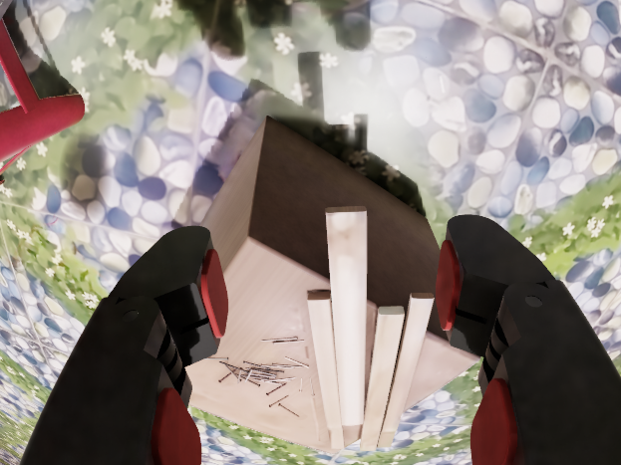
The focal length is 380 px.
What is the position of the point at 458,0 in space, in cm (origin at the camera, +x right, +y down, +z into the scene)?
(16.6, -26.9, 35.2)

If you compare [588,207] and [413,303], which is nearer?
[413,303]

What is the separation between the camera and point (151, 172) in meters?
0.488

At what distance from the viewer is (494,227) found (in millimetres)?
150

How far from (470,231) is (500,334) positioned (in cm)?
5.1

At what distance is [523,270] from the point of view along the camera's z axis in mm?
122

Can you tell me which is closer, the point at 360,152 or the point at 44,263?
the point at 360,152

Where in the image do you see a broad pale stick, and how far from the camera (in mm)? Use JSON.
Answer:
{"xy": [340, 229], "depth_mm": 223}

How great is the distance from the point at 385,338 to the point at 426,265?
13.4 centimetres

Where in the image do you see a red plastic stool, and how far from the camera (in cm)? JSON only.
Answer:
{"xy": [59, 115], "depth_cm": 38.8}

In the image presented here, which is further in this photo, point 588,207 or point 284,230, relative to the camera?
point 588,207

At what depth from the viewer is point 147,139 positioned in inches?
18.18

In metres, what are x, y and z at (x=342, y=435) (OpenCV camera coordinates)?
(0.033, 0.219, 0.363)

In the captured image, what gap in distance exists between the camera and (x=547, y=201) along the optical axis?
482mm

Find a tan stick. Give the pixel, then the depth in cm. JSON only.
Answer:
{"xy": [379, 392], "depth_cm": 31.1}

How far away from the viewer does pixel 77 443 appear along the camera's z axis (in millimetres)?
70

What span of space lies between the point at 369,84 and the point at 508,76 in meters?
0.179

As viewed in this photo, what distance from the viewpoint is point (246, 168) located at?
37.4 cm

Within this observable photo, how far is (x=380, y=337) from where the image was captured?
0.271m

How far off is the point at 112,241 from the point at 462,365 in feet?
1.750
